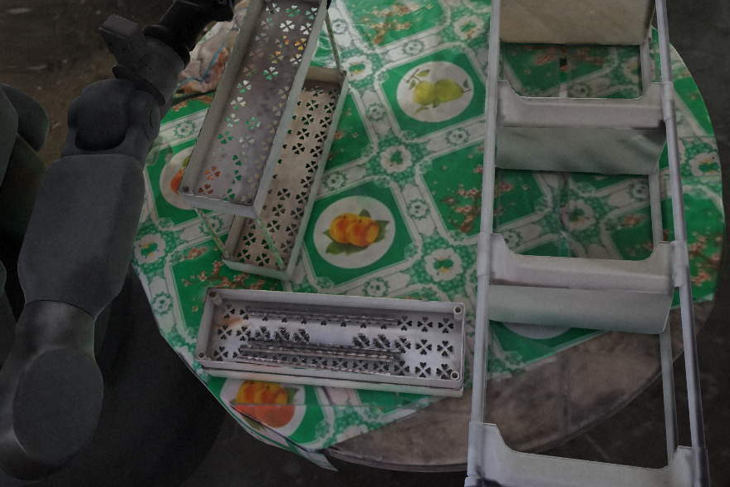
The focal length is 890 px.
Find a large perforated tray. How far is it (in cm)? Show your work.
Position in the image: (237, 58)
Edge pixels: (218, 82), (295, 108)
Size in pixels = √((295 - 218)² + (108 - 82)²) = 81 px
Real size ≈ 10.5 cm
Depth = focal length × real size / size in pixels = 890 × 10.5 / 81 = 115.4 cm
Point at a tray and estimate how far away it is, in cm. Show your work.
Position in the image: (208, 316)
Edge pixels: (200, 325), (463, 346)
Size in pixels = √((463 - 200)² + (346 - 325)²) = 264 px
Real size ≈ 34.3 cm
Depth = focal length × real size / size in pixels = 890 × 34.3 / 264 = 115.6 cm
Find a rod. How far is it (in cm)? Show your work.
Position in the image: (342, 317)
Edge pixels: (247, 311), (397, 321)
Size in pixels = √((397 - 247)² + (321 - 311)²) = 150 px
Real size ≈ 19.9 cm
Depth = focal length × real size / size in pixels = 890 × 19.9 / 150 = 118.1 cm
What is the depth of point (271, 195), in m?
1.314
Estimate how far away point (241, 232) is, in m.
1.291
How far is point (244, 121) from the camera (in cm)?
114.7
